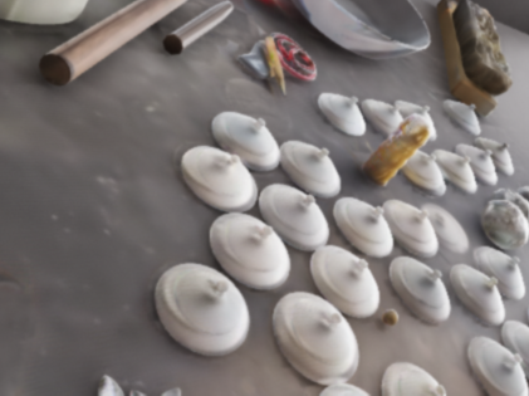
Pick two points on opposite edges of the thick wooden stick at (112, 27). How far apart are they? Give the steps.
True span ≈ 1.1 cm
Endpoints: (106, 18), (123, 43)
Span in pixels = √((123 − 106)² + (43 − 18)²) = 30 px
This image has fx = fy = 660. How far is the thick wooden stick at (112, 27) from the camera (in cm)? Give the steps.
Depth = focal length × true span / span in pixels = 660 × 1.1 / 30 = 24.2 cm
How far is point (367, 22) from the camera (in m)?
0.434
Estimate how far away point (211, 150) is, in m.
0.232
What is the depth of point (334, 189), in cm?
26.7
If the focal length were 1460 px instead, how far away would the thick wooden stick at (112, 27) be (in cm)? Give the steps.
Depth = focal length × true span / span in pixels = 1460 × 1.1 / 30 = 53.5 cm
